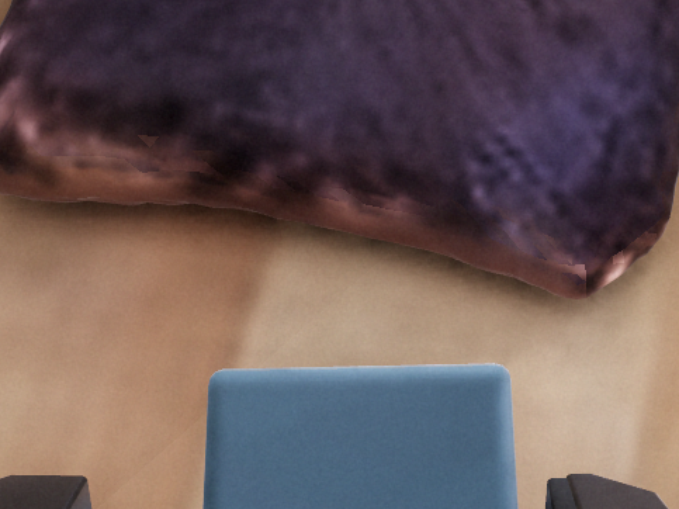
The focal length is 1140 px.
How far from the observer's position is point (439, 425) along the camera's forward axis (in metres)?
0.109

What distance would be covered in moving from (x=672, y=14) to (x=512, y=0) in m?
0.024

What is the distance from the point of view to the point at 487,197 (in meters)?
0.159

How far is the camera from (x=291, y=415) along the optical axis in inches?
4.33

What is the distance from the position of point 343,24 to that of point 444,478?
0.081m

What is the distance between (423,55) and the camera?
164 millimetres

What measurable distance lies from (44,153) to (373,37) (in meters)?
0.051

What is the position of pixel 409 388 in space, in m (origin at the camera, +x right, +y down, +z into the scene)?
(0.007, 0.013, 0.110)

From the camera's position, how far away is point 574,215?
158 mm

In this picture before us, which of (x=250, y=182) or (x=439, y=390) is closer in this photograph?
(x=439, y=390)

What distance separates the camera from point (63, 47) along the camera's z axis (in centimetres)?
16.9

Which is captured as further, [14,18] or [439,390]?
[14,18]

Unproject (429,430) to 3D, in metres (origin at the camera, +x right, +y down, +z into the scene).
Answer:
(0.009, 0.017, 0.109)

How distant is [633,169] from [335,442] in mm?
72

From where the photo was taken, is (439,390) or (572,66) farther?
(572,66)

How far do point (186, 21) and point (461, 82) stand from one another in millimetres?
41

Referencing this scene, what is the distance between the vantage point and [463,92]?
16.2 cm

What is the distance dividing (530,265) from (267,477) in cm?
6.6

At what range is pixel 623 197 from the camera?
0.159 m

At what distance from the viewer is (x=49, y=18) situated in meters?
0.171

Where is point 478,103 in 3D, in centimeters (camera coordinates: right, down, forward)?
(2.0, -2.1, 16.1)
